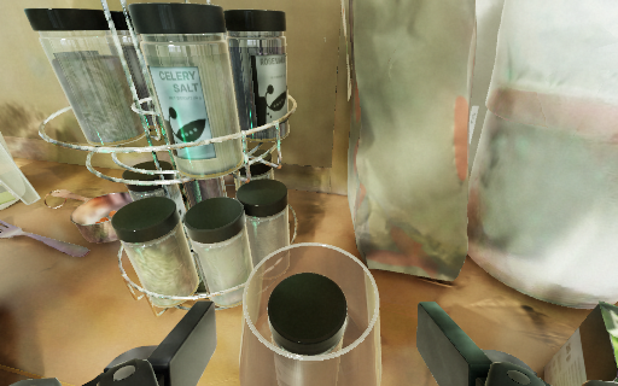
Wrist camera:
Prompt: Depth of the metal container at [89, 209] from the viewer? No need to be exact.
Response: Around 35 cm.

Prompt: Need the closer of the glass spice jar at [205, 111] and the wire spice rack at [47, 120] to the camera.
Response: The glass spice jar.

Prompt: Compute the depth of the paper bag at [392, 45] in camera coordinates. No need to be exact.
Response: Around 19 cm.

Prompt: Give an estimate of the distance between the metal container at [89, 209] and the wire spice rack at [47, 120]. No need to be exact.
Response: Around 21 cm.

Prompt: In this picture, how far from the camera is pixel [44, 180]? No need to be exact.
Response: Around 45 cm.

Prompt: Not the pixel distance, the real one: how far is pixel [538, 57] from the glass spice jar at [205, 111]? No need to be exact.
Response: Around 23 cm.

